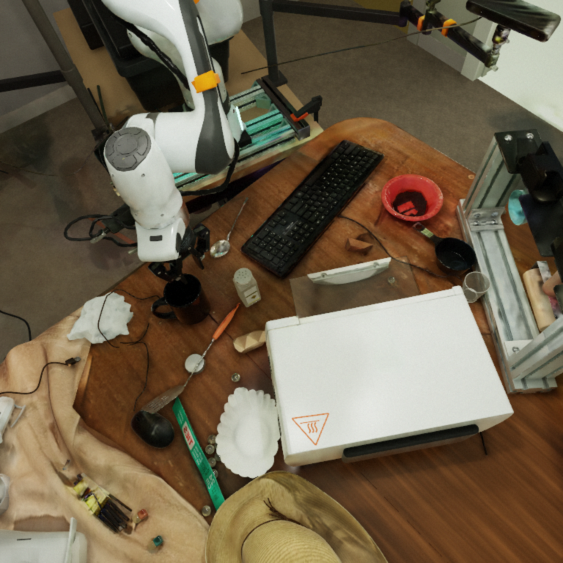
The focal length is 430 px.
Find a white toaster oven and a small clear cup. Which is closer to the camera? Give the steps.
White toaster oven: at (377, 348), depth ~ 70.6 cm
Small clear cup: at (473, 280), depth ~ 94.1 cm
Depths: 70.6 < 94.1
Closer to the camera: white toaster oven
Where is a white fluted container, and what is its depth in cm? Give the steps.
Location: (251, 449)
Edge pixels: (241, 476), (255, 390)
Size in pixels = sqrt((255 - 241)**2 + (476 - 390)**2) = 87 px
Real size ~ 15.8 cm
Depth = focal length * real size / size in pixels = 430 * 15.8 / 87 = 78.1 cm
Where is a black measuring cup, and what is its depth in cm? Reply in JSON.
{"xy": [448, 257], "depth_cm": 100.9}
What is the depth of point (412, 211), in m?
1.084
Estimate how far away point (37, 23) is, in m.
1.029
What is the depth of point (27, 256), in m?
2.100
